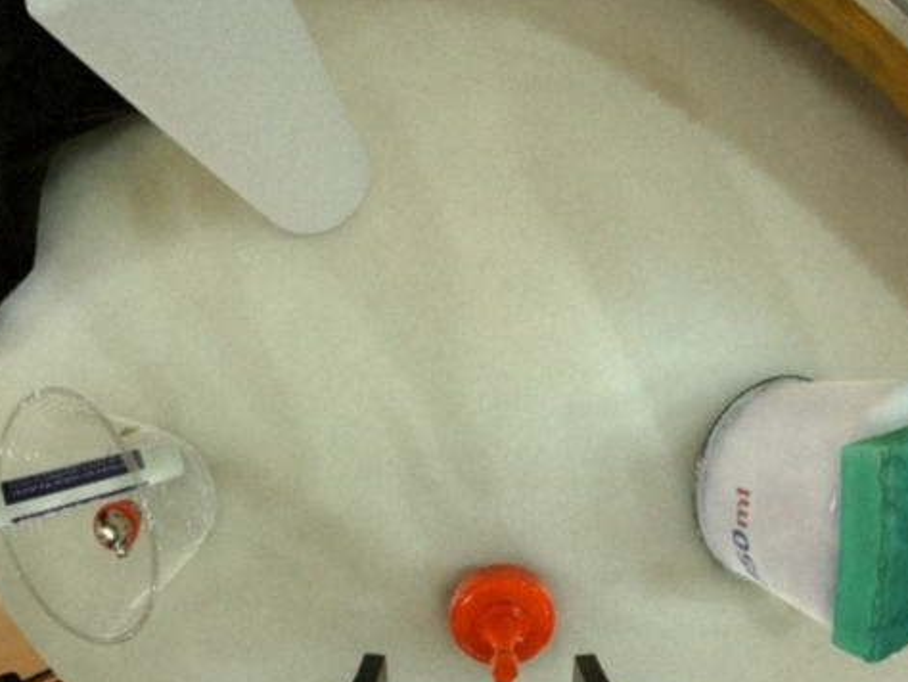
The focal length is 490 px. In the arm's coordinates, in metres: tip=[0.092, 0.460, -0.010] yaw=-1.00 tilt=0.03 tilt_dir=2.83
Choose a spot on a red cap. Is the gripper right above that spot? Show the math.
Red cap: at (497, 629)
Going straight down, the gripper lands at: (481, 647)
Error right in the picture ≈ 0.006 m
Error up in the picture ≈ 0.014 m
Picture right, in the arm's axes = (cos(yaw), sin(yaw)) = (cos(-1.00), sin(-1.00)) = (0.540, -0.841)
Picture up, in the arm's axes = (-sin(yaw), cos(yaw)) = (0.841, 0.540)
Move = error right × picture right + error up × picture up = 0.006 × (0.540, -0.841) + 0.014 × (0.841, 0.540) = (0.015, 0.003) m
New position = tip + move = (0.092, 0.460) + (0.015, 0.003) = (0.107, 0.463) m
Distance to move = √(0.015² + 0.003²) = 0.015 m
Lined up (within 0.02 m)? 0.015 < 0.02, so yes
